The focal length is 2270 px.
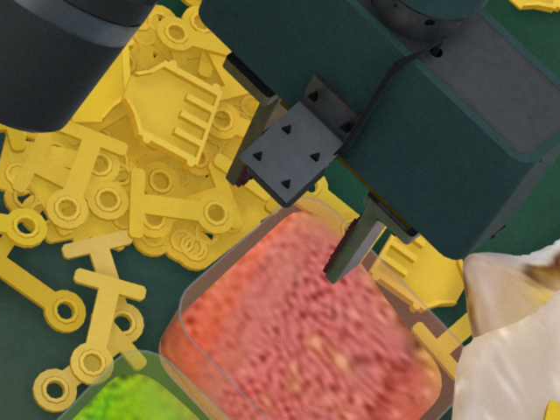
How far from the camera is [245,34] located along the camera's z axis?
0.912 m

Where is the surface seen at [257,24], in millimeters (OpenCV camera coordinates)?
(-9, -74, 904)

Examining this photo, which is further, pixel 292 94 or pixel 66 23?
pixel 292 94

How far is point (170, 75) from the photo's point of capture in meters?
1.103

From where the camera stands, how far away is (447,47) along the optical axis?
862mm

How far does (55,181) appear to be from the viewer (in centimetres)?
107.2

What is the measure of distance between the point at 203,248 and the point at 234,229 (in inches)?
0.79

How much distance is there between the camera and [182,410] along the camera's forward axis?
1040 millimetres

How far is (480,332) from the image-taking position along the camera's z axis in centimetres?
108.3

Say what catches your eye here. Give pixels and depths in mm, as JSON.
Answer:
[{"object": "yellow plastic toy", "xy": [40, 395], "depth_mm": 1031}]

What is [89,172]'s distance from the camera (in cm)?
107.7

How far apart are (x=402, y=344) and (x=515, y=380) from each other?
0.125 m

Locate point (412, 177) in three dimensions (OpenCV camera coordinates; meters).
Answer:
(0.052, -0.013, 0.887)

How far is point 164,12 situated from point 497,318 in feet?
0.743

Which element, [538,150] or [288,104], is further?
[288,104]

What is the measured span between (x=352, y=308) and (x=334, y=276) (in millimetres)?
117

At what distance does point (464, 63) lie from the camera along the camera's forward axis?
860mm
